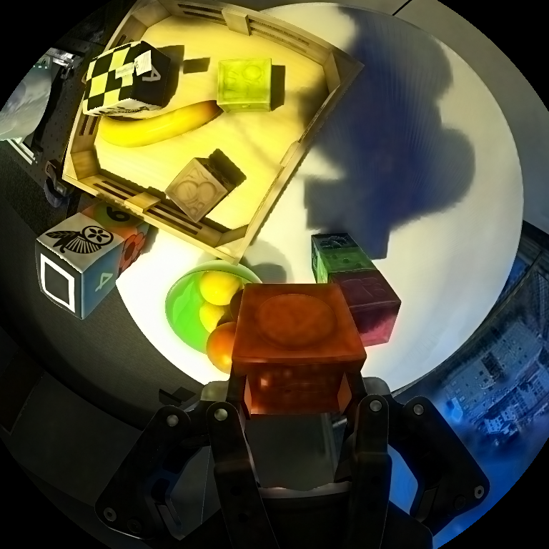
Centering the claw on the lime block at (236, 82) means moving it 0.05 m to the left and 0.17 m up.
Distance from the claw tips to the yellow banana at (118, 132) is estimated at 0.30 m.
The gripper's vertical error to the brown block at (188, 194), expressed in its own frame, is 0.06 m up.
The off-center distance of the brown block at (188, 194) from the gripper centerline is 0.10 m to the left.
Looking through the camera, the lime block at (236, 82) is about 0.16 m away.
